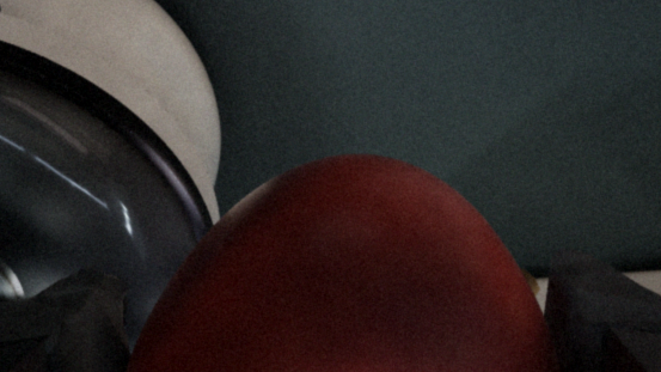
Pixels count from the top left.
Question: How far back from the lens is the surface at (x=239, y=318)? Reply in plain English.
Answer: Measured from the camera, the surface at (x=239, y=318) is 13.5 cm away.

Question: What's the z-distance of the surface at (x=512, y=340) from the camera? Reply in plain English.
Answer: The camera is separated from the surface at (x=512, y=340) by 13.3 cm.

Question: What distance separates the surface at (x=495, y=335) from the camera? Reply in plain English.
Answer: The camera's distance to the surface at (x=495, y=335) comes out to 13.2 cm.

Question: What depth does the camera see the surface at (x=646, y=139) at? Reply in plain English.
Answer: Looking through the camera, the surface at (x=646, y=139) is about 29.6 cm away.

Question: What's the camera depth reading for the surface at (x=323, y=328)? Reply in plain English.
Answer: In this image, the depth of the surface at (x=323, y=328) is roughly 13.1 cm.

